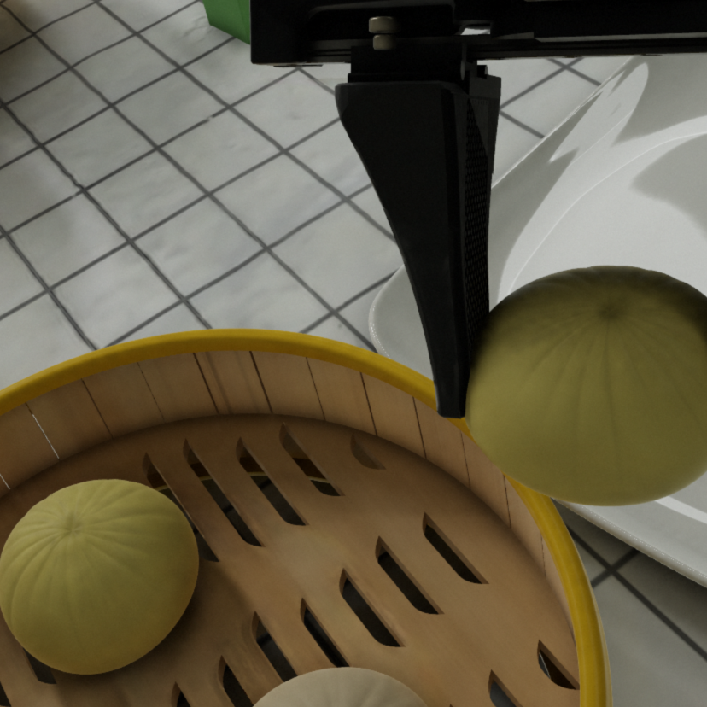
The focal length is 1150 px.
In the actual world, the yellow steamed bun at (57, 567) is how far from the spot at pixel (186, 687)? Use cm. No need to be exact. Answer in a sentence. -> The distance is about 5 centimetres.
What is the true 3D distance from the spot at pixel (172, 13) to the spot at pixel (219, 181)? Use cm. No need to be exact. Tell me briefly. -> approx 15 centimetres
Which of these is closer to the viewer: the spot at pixel (186, 687) or the spot at pixel (469, 323)? Answer in a sentence. -> The spot at pixel (469, 323) is nearer the lens.
How much distance separates the camera from the yellow steamed bun at (57, 567)? Use cm. No need to be exact. Answer in a sentence. -> It's about 30 centimetres away.
Report the depth value at the spot at pixel (499, 250). Use cm. No need to be exact. Tell me briefly. -> Maybe 42 centimetres.
the spot at pixel (492, 466) further from lens than the spot at pixel (172, 13) -> No
Quick check: how far is the spot at pixel (458, 609) from the spot at pixel (469, 323)? Use cm. No need to be exact. Tell me briefly. -> About 11 centimetres.
